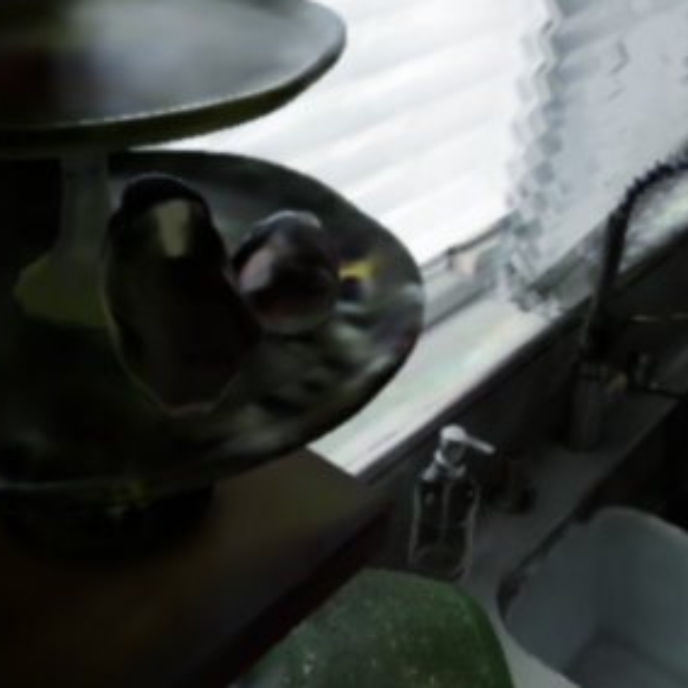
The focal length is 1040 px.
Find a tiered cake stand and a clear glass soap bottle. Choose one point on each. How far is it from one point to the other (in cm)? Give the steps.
Tiered cake stand: pixel (144, 30), depth ≈ 46.0 cm
Clear glass soap bottle: pixel (439, 517), depth ≈ 112.1 cm
Offset in the image plane ≈ 48.5 cm
Depth offset = 112.1 − 46.0 = 66.1 cm
Total distance = √(offset in the image plane² + depth offset²) = √(48.5² + 66.1²) = 82.0 cm
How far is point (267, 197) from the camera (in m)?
0.582
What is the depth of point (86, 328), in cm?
46.2
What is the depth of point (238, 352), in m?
0.384
